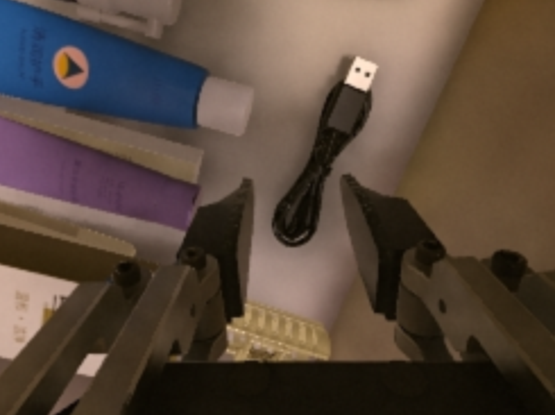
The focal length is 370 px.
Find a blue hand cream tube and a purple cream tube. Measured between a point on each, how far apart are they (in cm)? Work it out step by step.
Blue hand cream tube: pixel (107, 75), depth ~ 16.2 cm
Purple cream tube: pixel (62, 164), depth ~ 16.1 cm
Gap across the image ~ 4.4 cm
Depth gap = 16.2 - 16.1 = 0.1 cm
Distance = sqrt(gap across the image**2 + depth gap**2) = sqrt(4.4**2 + 0.1**2) = 4.4 cm
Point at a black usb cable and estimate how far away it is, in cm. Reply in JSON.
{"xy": [336, 112], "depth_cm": 17.1}
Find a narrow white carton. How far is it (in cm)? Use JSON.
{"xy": [171, 153], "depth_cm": 17.9}
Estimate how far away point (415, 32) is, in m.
0.178
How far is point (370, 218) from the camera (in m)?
0.092
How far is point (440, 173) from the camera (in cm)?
16.9
